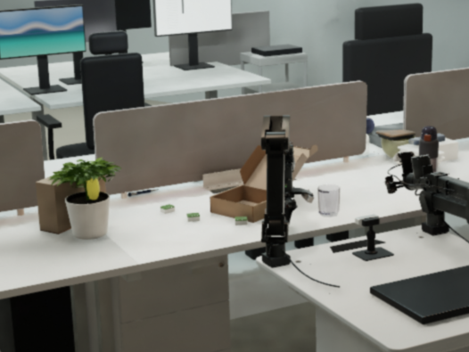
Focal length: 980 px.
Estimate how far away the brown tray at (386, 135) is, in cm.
426.4
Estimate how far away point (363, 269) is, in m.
2.983
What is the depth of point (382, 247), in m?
3.177
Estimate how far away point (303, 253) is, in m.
3.138
